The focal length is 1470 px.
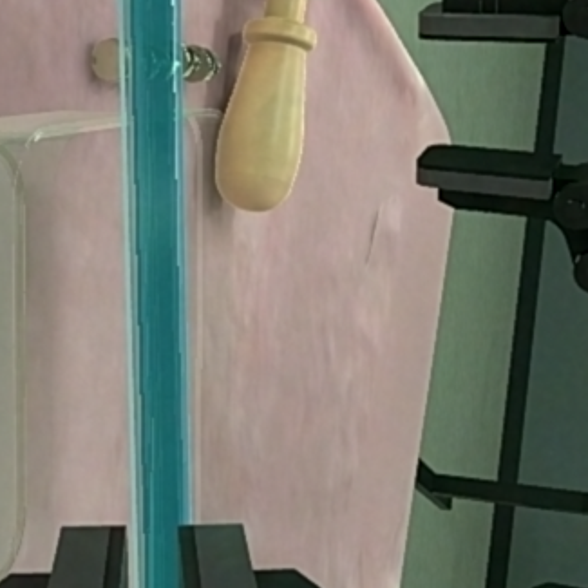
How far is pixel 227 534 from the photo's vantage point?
14.8 centimetres

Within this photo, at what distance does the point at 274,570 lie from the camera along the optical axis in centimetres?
14.9

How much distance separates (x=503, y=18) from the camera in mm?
391

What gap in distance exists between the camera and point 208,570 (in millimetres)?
139

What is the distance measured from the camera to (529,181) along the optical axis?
40.4 centimetres

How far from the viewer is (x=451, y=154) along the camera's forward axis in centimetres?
42.1

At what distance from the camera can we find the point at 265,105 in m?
0.521

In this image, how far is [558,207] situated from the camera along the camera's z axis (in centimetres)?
40.3
